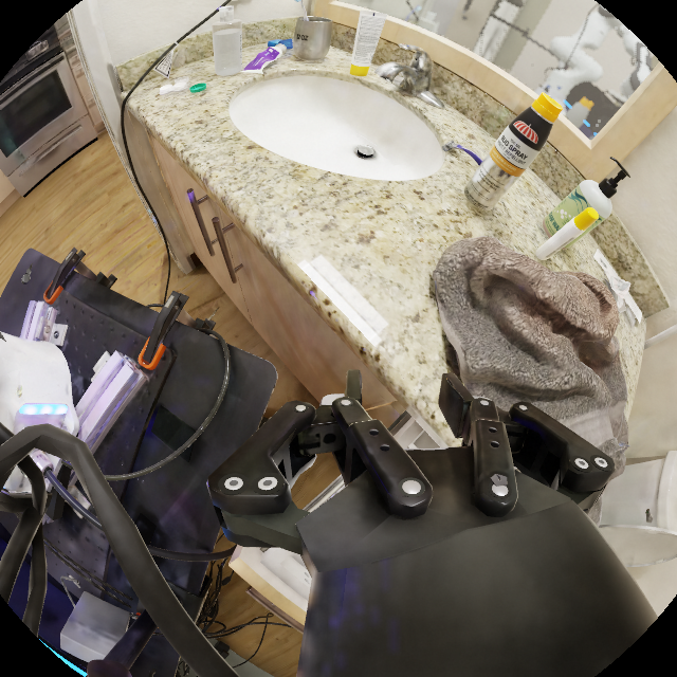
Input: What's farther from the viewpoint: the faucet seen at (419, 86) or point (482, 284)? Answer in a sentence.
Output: The faucet seen at (419, 86) is further.
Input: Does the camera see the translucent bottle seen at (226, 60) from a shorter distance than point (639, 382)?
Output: Yes.
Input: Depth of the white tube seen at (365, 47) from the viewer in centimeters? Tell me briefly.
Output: Depth: 38.4 cm.
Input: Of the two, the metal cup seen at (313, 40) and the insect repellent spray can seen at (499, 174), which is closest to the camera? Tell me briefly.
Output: The insect repellent spray can, I think.
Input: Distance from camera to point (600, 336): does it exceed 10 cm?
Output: Yes.
